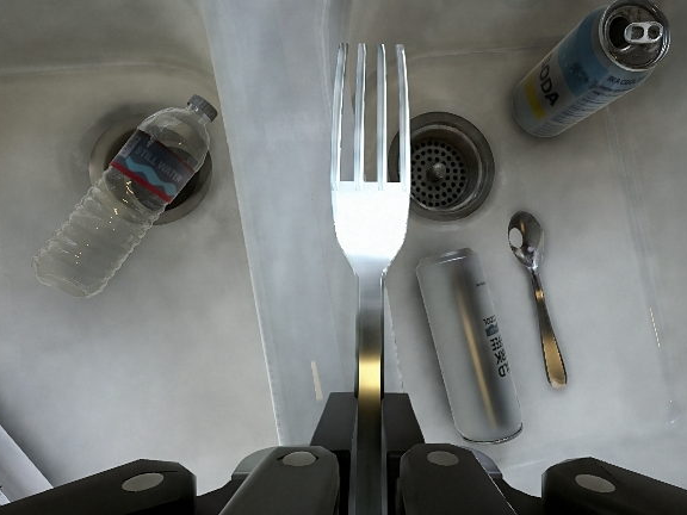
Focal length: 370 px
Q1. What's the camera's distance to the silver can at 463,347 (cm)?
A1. Approximately 29.4 centimeters.

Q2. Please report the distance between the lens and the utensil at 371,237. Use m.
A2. The utensil at 371,237 sits about 0.098 meters away.

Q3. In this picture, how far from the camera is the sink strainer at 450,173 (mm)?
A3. Around 388 millimeters.

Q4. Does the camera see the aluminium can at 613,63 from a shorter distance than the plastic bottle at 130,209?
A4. yes

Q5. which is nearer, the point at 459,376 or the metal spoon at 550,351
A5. The point at 459,376 is in front.

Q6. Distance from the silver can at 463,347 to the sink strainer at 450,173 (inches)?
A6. Roughly 7.4 inches.

